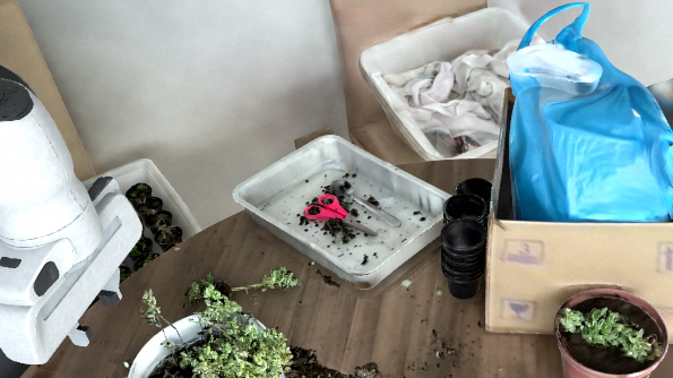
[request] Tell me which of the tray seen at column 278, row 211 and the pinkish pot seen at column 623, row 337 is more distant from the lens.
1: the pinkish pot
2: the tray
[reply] 2
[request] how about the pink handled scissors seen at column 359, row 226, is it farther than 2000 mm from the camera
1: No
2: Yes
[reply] 1
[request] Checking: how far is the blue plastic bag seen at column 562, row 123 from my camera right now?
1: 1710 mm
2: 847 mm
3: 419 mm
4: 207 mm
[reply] 2
